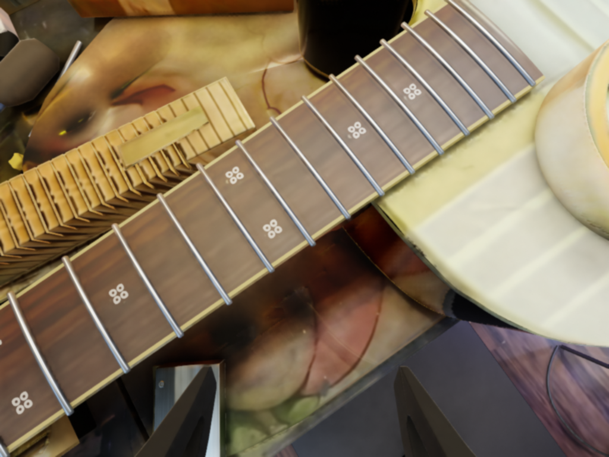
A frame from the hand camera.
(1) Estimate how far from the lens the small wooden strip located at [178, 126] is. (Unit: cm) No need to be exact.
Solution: about 20cm
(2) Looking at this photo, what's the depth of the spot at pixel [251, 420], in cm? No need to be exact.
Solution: about 20cm
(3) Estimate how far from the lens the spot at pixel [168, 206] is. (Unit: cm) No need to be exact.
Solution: about 12cm
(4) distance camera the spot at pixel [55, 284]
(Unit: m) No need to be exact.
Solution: about 0.11m
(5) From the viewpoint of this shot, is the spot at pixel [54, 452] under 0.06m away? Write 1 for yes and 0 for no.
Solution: 0
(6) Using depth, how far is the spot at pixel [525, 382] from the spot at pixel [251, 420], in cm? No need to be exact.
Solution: about 124cm
